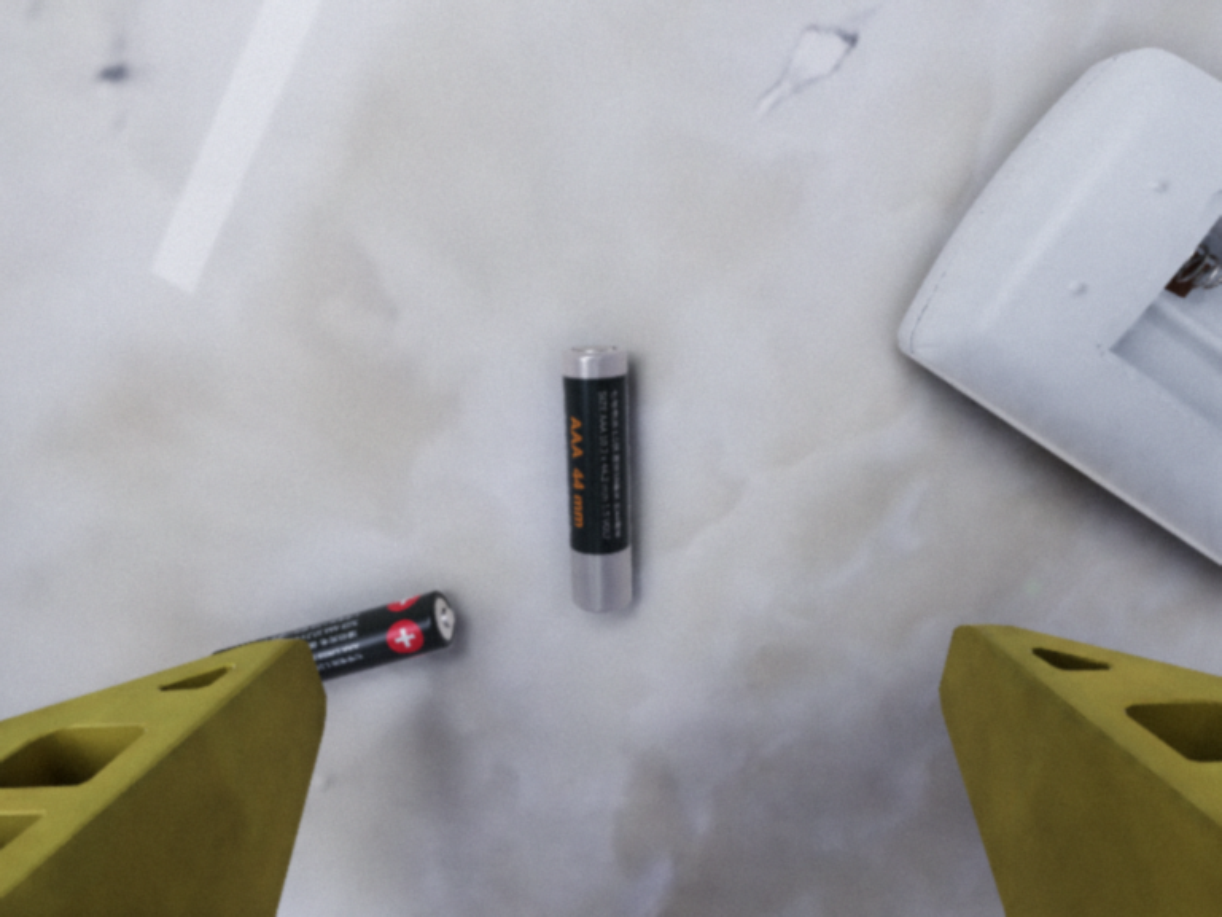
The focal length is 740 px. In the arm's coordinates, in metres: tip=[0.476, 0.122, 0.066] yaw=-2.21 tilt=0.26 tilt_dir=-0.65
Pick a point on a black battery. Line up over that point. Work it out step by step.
Black battery: pixel (396, 643)
Going straight down, the gripper lands at: (628, 566)
Gap right in the picture ≈ -0.039 m
Gap up in the picture ≈ -0.011 m
Picture right, in the arm's axes = (cos(yaw), sin(yaw)) = (cos(-2.21), sin(-2.21)) = (-0.597, -0.803)
Picture up, in the arm's axes = (-sin(yaw), cos(yaw)) = (0.803, -0.597)
Move = gap right · picture right + gap up · picture up = -0.039 · (-0.597, -0.803) + (-0.011) · (0.803, -0.597) = (0.014, 0.038) m
New position = tip + move = (0.476, 0.122) + (0.014, 0.038) = (0.490, 0.160) m
Distance to move = √(0.014² + 0.038²) = 0.040 m
Lined up already (within 0.02 m)? 0.040 ≥ 0.02, so no
